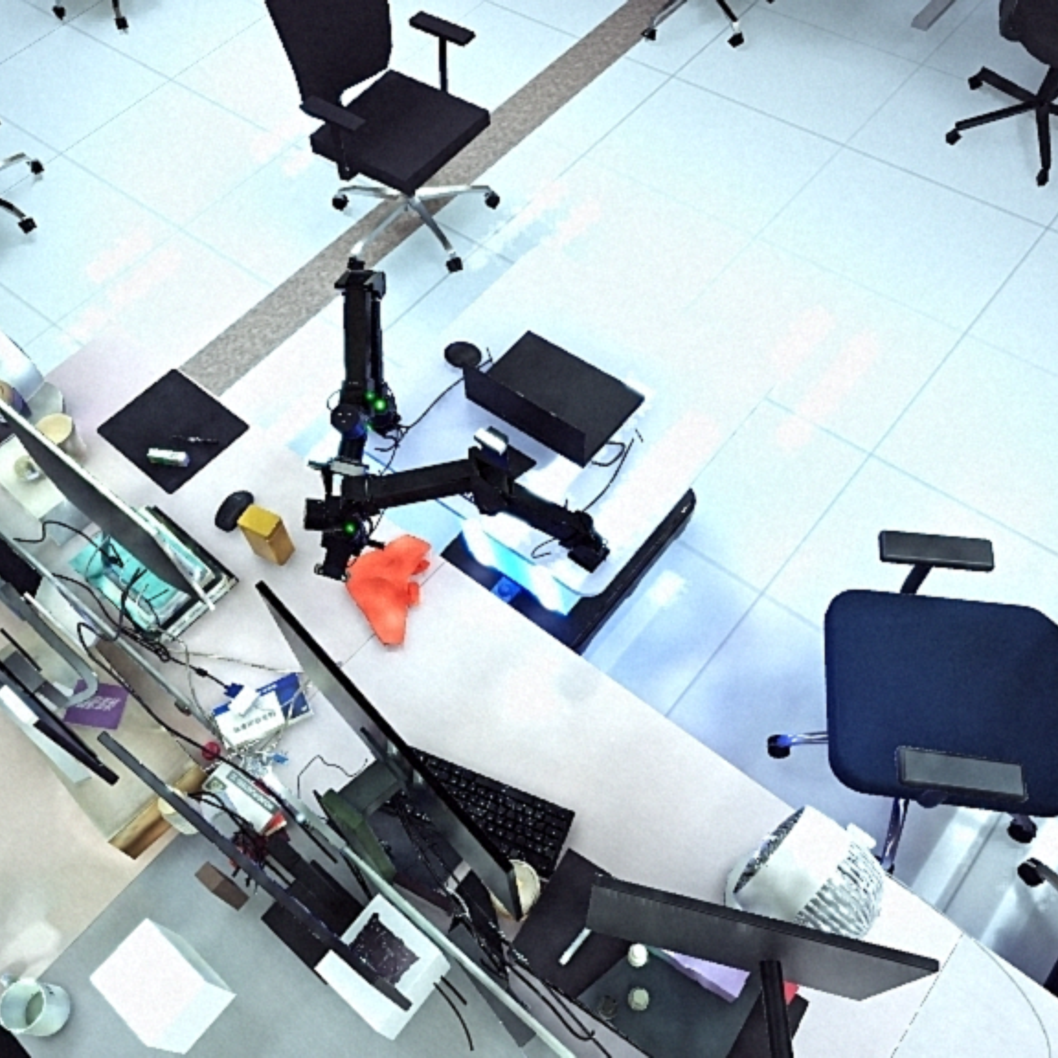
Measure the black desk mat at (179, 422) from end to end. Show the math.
True size: about 24.8 cm
Opposite edges: (133, 462), (211, 396)
Size in the image = sqrt((211 - 133)^2 + (462 - 396)^2) = 102 px
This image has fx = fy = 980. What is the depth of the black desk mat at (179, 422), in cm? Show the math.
Distance = focal length * true size / size in the image = 980 * 24.8 / 102 = 238.3 cm
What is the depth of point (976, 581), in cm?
281.8
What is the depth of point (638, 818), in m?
1.807
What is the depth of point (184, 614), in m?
2.056
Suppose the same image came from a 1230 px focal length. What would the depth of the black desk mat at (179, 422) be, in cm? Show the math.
Distance = focal length * true size / size in the image = 1230 * 24.8 / 102 = 299.1 cm
